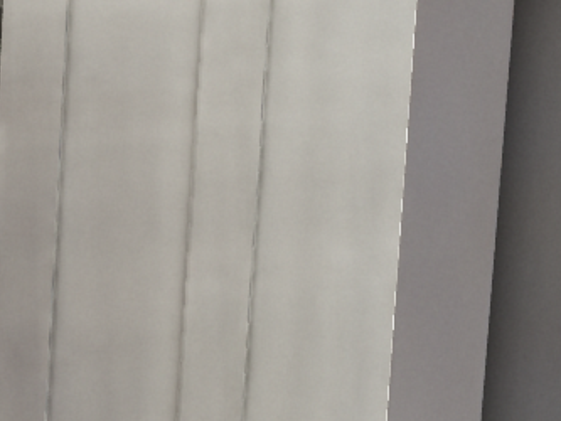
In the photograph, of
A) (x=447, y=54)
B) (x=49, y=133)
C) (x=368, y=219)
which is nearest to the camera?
(x=447, y=54)

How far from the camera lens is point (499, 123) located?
115.7 cm

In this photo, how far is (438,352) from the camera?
1178 mm

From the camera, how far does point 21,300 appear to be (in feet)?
6.057

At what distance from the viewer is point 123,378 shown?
1.814 meters

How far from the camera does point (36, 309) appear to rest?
1840mm

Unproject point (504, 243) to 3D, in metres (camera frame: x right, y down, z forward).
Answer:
(0.225, 0.033, 1.177)

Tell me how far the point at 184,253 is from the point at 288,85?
11.85 inches

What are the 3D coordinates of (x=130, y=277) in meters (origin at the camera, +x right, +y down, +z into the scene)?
(-0.232, 0.103, 1.805)

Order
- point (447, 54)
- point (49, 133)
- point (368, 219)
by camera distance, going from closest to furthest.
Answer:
point (447, 54), point (368, 219), point (49, 133)

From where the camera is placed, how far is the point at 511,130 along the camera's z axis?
3.838 ft

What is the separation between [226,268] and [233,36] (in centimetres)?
34.6

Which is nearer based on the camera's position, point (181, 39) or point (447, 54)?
point (447, 54)

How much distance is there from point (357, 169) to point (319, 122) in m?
0.090

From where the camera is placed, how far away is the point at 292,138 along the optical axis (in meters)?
1.730

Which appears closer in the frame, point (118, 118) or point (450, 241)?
point (450, 241)

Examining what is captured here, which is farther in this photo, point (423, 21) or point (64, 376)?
point (64, 376)

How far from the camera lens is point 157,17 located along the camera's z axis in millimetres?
1779

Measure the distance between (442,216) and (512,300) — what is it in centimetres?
11.2

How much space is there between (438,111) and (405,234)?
12.7 centimetres

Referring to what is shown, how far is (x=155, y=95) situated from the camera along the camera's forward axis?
178.4 cm

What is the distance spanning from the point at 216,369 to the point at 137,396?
14.2 cm

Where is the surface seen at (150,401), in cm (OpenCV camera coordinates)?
(-20.1, 29.6, 180.3)
